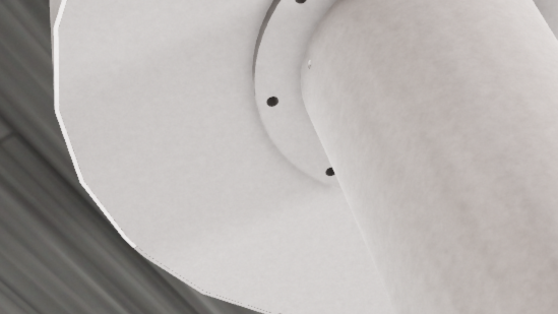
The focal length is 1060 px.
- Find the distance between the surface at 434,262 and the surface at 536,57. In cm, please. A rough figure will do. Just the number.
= 16
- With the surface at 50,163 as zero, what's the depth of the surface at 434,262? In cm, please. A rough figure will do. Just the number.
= -66
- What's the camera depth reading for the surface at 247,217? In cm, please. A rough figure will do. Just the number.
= 85
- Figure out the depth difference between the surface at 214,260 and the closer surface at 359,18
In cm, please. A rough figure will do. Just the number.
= 18
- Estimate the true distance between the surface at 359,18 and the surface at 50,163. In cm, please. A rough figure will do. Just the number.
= 62
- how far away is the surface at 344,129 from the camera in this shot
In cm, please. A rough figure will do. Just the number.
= 67
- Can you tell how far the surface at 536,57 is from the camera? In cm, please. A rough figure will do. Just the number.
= 63
